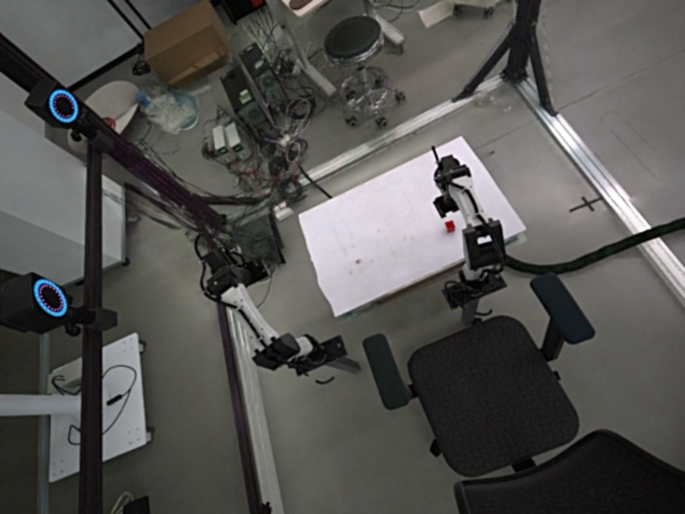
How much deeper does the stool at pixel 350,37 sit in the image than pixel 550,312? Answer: 0.89m
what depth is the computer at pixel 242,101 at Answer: 2.30m
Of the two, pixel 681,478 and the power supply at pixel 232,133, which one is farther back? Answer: the power supply at pixel 232,133
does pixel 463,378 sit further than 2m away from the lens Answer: no
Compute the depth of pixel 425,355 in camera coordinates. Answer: 1.37m
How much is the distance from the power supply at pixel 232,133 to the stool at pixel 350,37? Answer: 1.07m
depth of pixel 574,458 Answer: 1.01m
